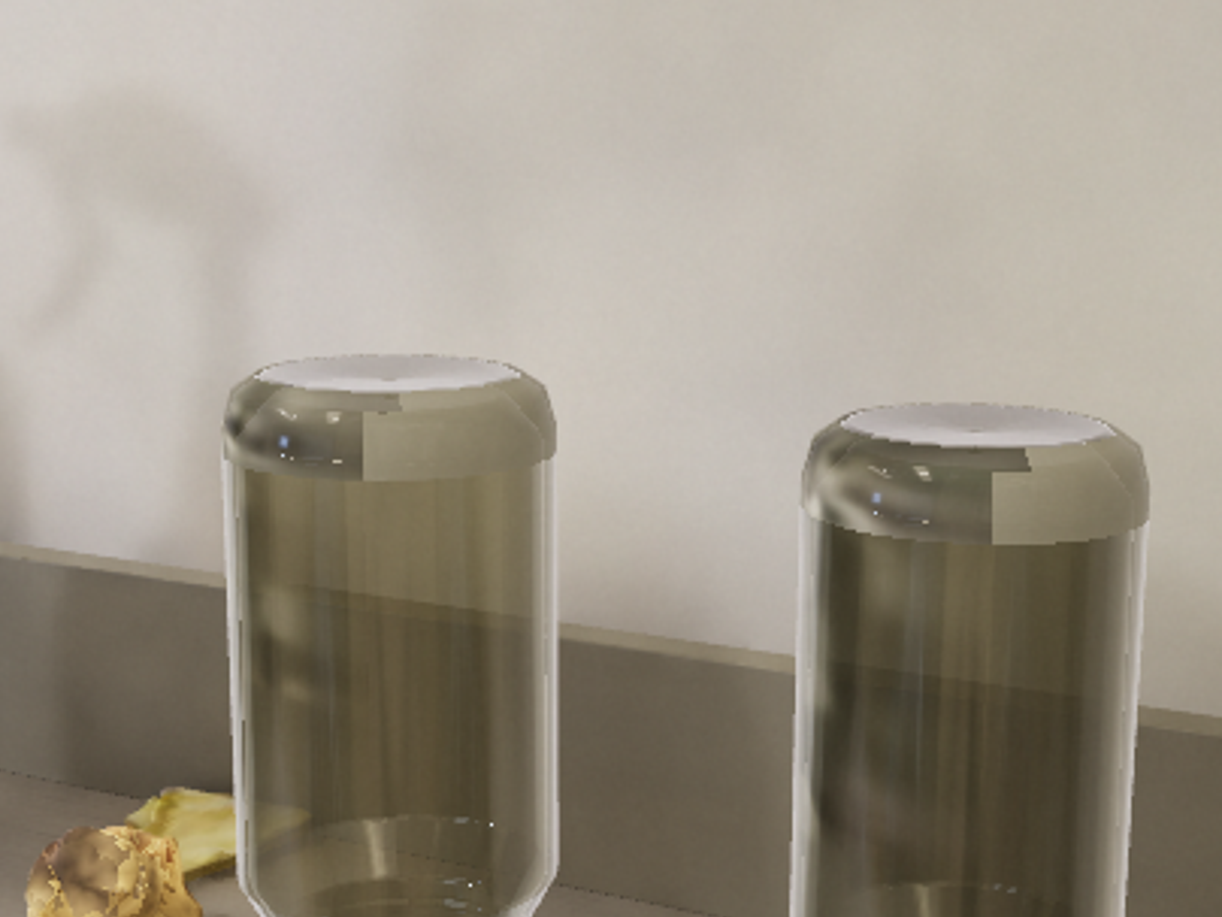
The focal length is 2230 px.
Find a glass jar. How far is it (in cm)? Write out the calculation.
Location: (397, 479)
Edges: (229, 691), (555, 691)
Size in the image = 555 - 229 = 326 px
Actual size ≈ 10.7 cm
Depth = focal length · actual size / size in the image = 2230 · 10.7 / 326 = 73.2 cm
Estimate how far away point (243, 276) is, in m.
0.91
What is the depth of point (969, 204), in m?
0.76
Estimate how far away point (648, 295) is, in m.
0.82
